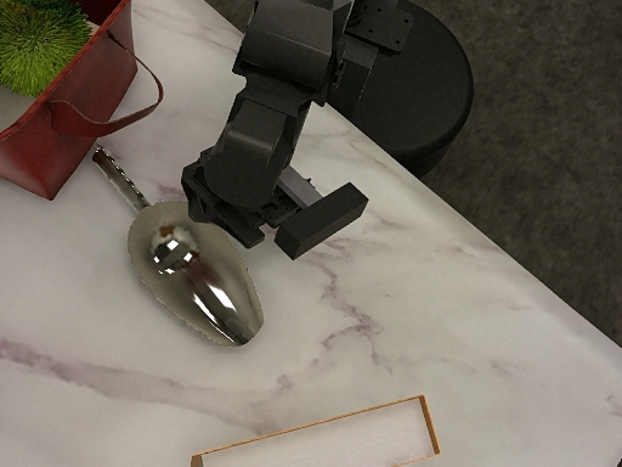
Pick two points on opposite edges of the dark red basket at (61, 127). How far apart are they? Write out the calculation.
True size ~ 22.1 cm
Opposite edges: (39, 195), (131, 20)
Apparent size = sqrt((131 - 39)**2 + (195 - 20)**2) = 198 px
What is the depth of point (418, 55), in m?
1.66
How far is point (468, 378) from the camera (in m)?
0.85
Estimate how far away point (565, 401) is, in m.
0.86
